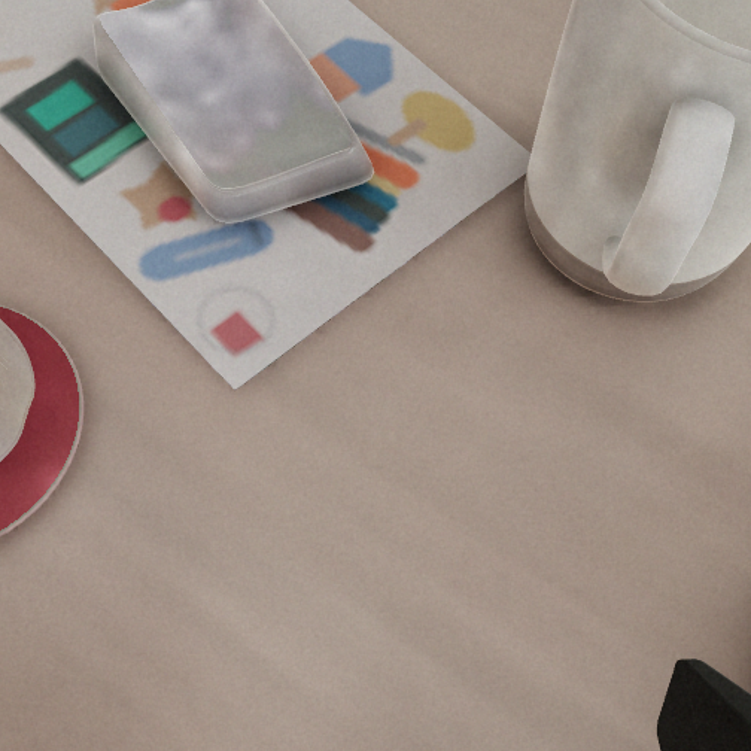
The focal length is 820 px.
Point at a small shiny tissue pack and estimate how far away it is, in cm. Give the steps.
Position in the image: (210, 90)
Opposite edges: (161, 152), (299, 49)
Size in pixels = sqrt((299 - 161)^2 + (152 - 49)^2) = 172 px
Actual size: about 6.3 cm
Depth = focal length * actual size / size in pixels = 820 * 6.3 / 172 = 30.0 cm
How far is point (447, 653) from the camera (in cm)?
24.1
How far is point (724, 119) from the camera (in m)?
0.193
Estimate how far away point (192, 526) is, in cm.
25.3
